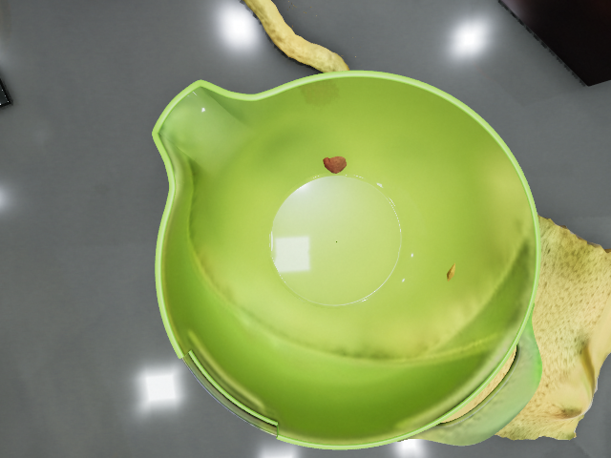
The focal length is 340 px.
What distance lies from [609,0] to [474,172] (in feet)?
0.392

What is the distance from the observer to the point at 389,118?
0.194m

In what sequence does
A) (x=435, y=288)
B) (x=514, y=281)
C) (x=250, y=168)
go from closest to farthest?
(x=514, y=281) < (x=250, y=168) < (x=435, y=288)

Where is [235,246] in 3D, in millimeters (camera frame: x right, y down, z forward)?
(-46, 12, 232)

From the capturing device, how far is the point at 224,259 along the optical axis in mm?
225

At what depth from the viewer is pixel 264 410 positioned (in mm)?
186

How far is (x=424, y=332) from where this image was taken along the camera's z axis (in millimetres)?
228

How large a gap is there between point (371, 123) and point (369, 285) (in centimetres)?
11.9

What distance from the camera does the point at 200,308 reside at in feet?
0.645

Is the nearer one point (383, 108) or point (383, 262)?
point (383, 108)

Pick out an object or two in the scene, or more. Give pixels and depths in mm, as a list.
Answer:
- green bowl [296,316]: 250 mm

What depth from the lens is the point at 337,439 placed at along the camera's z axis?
0.595ft

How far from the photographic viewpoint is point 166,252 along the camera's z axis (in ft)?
0.538

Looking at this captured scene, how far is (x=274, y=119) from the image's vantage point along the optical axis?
0.182m

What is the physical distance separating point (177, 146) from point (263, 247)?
0.101 m

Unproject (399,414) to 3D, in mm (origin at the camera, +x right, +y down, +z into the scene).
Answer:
(54, 105, 191)

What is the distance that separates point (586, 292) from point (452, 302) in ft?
0.385

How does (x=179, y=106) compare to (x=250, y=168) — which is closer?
(x=179, y=106)
